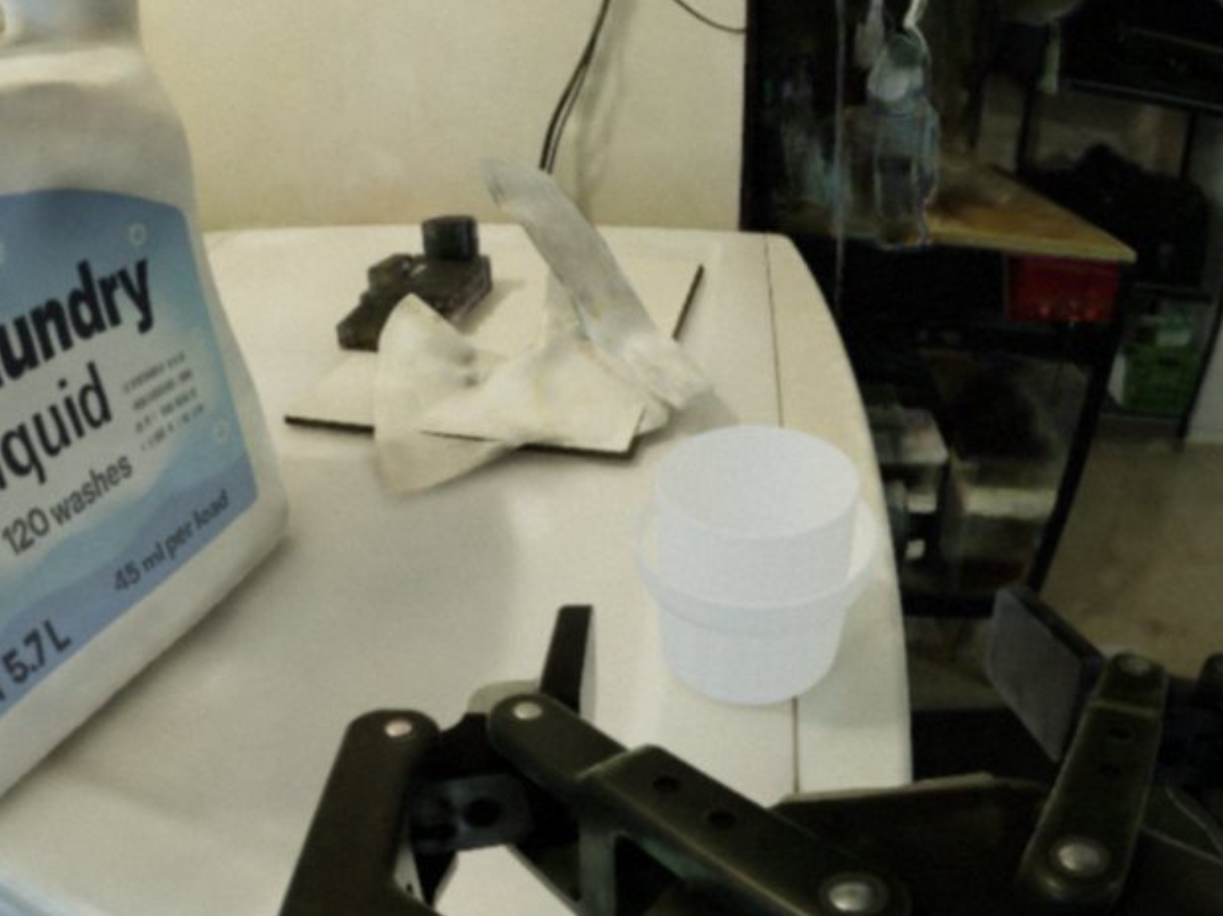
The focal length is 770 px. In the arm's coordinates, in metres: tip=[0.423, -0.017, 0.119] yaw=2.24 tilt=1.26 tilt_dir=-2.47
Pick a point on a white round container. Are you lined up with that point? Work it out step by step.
White round container: pixel (776, 513)
Going straight down, the gripper lands at: (761, 778)
Error right in the image ≈ 0.011 m
Error up in the image ≈ 0.080 m
Image right, in the arm's axes = (cos(yaw), sin(yaw)) = (cos(2.24), sin(2.24)) = (-0.620, 0.784)
Image up, in the arm's axes = (-sin(yaw), cos(yaw)) = (-0.784, -0.620)
Move = error right × image right + error up × image up = 0.011 × (-0.620, 0.784) + 0.080 × (-0.784, -0.620) = (-0.070, -0.041) m
New position = tip + move = (0.423, -0.017) + (-0.070, -0.041) = (0.353, -0.058) m
Distance to move = √((-0.070)² + (-0.041)²) = 0.081 m
Lined up (within 0.02 m)? 0.081 ≥ 0.02, so no
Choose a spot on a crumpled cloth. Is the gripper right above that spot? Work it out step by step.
Crumpled cloth: pixel (416, 368)
Going straight down, the gripper lands at: (761, 778)
Error right in the image ≈ -0.147 m
Error up in the image ≈ 0.222 m
Image right, in the arm's axes = (cos(yaw), sin(yaw)) = (cos(2.24), sin(2.24)) = (-0.620, 0.784)
Image up, in the arm's axes = (-sin(yaw), cos(yaw)) = (-0.784, -0.620)
Move = error right × image right + error up × image up = -0.147 × (-0.620, 0.784) + 0.222 × (-0.784, -0.620) = (-0.083, -0.253) m
New position = tip + move = (0.423, -0.017) + (-0.083, -0.253) = (0.340, -0.270) m
Distance to move = √((-0.083)² + (-0.253)²) = 0.266 m
Lined up (within 0.02 m)? 0.266 ≥ 0.02, so no
